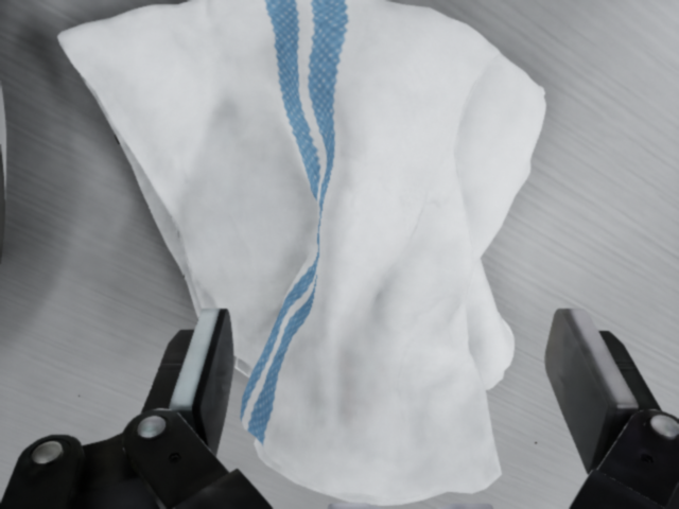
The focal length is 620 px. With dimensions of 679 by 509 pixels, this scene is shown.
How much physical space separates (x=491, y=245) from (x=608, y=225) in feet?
0.154

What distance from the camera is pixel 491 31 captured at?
20.9 cm

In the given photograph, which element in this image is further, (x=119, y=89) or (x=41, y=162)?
(x=41, y=162)

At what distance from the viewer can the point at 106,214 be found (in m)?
0.245

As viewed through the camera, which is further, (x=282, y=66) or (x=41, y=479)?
(x=282, y=66)

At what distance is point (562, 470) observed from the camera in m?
0.328

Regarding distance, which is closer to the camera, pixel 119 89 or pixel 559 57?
pixel 119 89

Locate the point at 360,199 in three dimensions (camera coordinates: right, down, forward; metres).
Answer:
(0.005, -0.014, 0.159)

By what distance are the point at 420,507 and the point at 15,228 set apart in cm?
25.1

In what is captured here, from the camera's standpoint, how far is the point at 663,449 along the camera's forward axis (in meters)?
0.118

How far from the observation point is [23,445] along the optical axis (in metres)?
0.316

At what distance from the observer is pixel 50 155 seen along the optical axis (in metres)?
0.232

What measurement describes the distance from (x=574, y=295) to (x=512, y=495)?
0.136m

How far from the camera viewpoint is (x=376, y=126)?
156 mm

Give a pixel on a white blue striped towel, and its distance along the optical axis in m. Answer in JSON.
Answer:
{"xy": [329, 239], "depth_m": 0.163}

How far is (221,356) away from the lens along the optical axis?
0.148 metres

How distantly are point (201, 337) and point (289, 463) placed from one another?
0.189ft

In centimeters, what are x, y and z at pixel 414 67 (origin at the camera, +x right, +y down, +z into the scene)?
(1.9, -4.8, 15.7)
